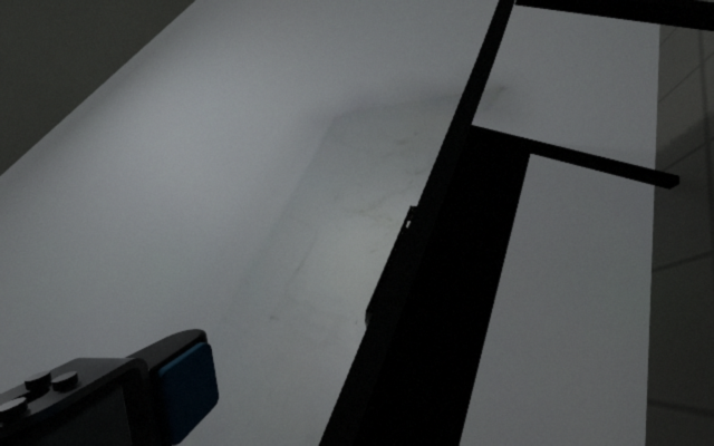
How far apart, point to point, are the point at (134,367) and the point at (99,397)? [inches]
0.3 inches
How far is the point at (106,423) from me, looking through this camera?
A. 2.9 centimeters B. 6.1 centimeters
B. 6.1 centimeters
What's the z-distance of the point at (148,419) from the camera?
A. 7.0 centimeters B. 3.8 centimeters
A. 7.0 centimeters
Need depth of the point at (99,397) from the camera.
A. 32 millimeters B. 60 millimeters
B. 60 millimeters
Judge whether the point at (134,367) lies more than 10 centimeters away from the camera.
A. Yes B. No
B. No
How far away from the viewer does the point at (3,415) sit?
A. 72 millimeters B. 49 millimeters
B. 49 millimeters
